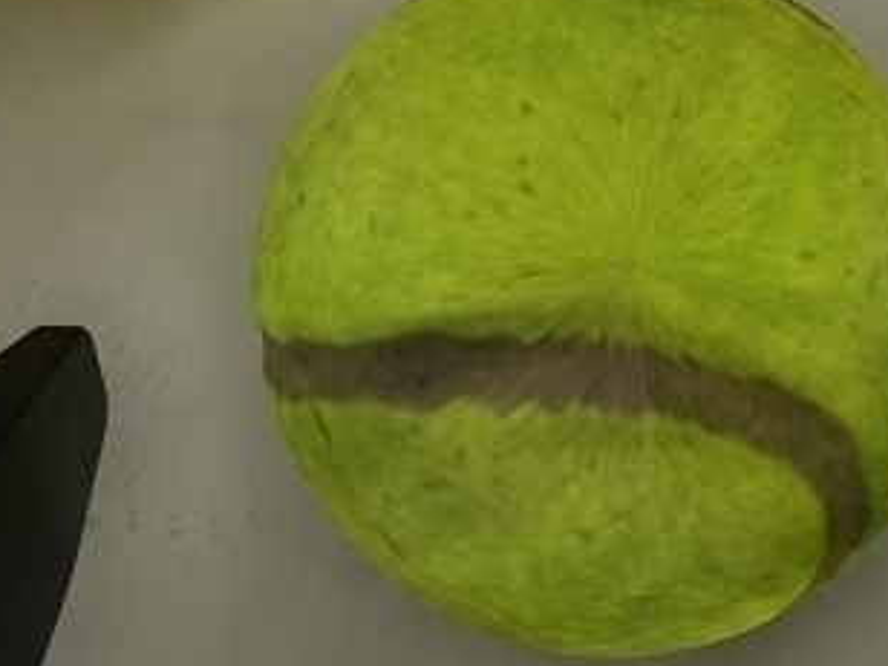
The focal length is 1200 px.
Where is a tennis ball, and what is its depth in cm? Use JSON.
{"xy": [687, 327], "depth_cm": 8.0}
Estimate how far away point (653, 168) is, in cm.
8.2
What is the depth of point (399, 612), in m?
0.140
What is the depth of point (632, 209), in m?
0.081
